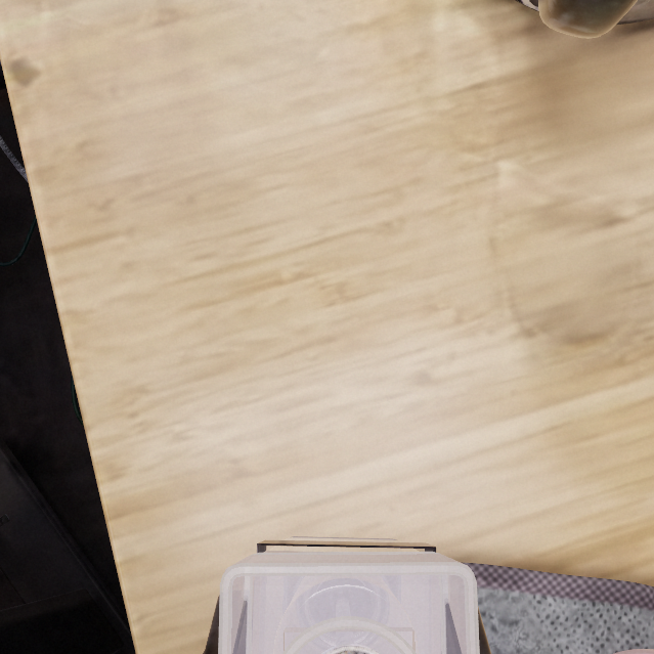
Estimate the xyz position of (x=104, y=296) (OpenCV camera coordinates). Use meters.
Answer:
(-0.097, -0.013, 0.355)

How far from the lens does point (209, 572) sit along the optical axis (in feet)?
1.07

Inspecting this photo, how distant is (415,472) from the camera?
1.105 feet

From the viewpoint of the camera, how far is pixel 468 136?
37.3 centimetres

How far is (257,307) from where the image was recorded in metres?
0.35

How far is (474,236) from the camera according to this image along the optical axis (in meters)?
0.36

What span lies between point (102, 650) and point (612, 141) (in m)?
0.77

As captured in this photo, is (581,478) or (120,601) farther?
(120,601)

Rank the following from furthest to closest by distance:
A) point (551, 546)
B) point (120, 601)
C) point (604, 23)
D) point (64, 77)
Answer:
point (120, 601)
point (64, 77)
point (551, 546)
point (604, 23)

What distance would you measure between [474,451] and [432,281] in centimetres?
7.6

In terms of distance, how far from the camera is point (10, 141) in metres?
1.18

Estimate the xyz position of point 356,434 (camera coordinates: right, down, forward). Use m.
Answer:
(0.013, 0.045, 0.341)

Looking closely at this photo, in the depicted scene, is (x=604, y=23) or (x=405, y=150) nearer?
(x=604, y=23)

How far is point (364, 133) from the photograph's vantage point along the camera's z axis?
1.225 feet

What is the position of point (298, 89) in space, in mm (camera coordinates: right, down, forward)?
(-13, -111, 379)

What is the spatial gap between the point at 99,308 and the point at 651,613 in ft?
0.85

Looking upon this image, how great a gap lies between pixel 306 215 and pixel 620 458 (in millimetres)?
172

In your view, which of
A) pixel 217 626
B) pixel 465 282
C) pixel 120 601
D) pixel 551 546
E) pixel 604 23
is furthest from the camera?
pixel 120 601

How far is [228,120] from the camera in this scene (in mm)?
375

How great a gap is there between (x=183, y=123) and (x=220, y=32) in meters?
0.05

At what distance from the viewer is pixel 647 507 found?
333mm

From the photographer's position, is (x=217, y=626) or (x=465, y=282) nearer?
(x=217, y=626)

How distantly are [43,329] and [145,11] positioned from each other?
0.80m
